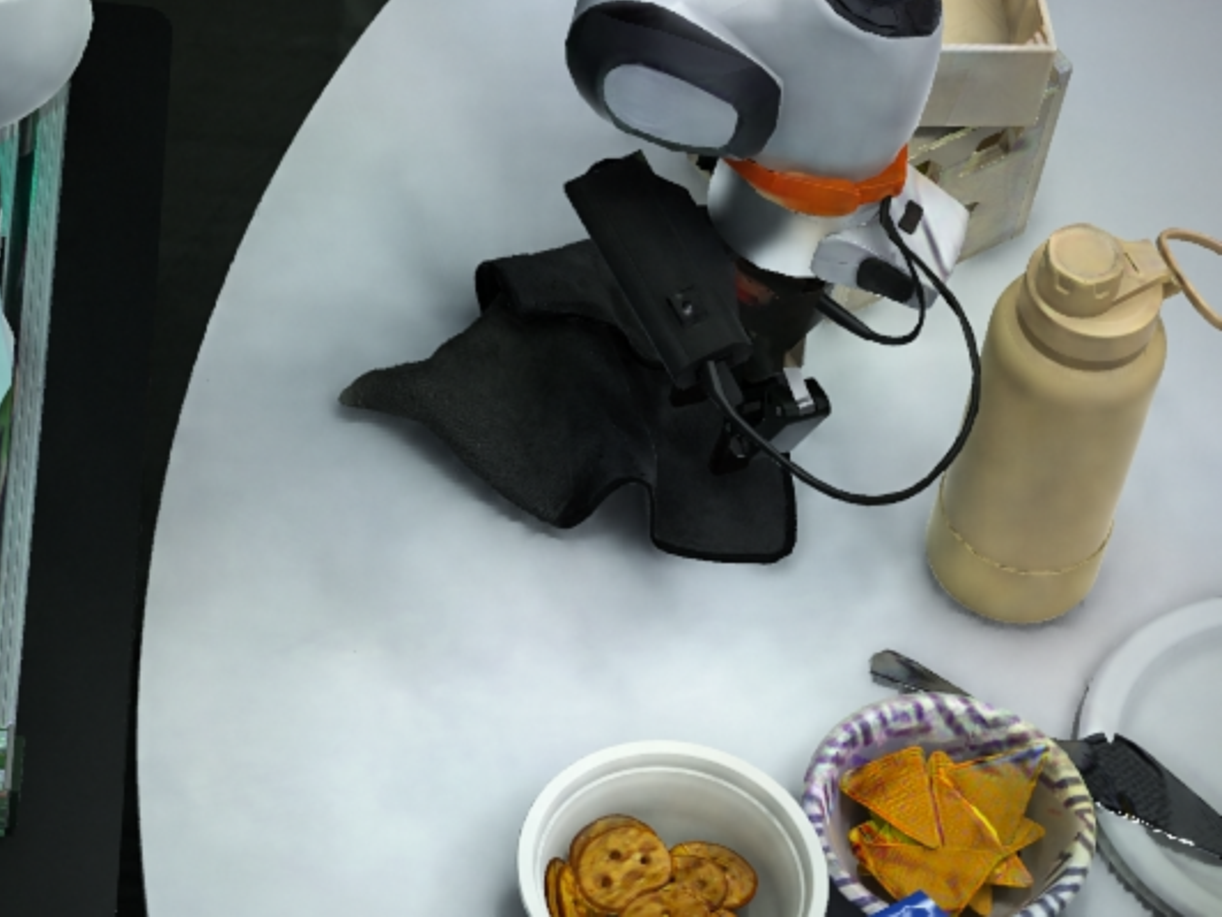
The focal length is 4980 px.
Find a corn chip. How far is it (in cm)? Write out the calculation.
Location: (993, 787)
Edge pixels: (976, 808), (1049, 746)
Span in pixels = √((1049 − 976)² + (808 − 746)²) = 96 px
True span ≈ 4.9 cm
Depth = focal length × true span ÷ span in pixels = 4980 × 4.9 ÷ 96 = 254.2 cm
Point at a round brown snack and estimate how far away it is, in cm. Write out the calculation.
Location: (715, 874)
Edge pixels: (673, 870), (727, 892)
Span in pixels = √((727 − 673)² + (892 − 870)²) = 58 px
True span ≈ 3.1 cm
Depth = focal length × true span ÷ span in pixels = 4980 × 3.1 ÷ 58 = 266.2 cm
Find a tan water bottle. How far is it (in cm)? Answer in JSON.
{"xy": [991, 541], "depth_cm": 259.3}
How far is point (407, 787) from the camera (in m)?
2.541
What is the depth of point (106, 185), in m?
2.637
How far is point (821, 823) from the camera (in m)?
2.508
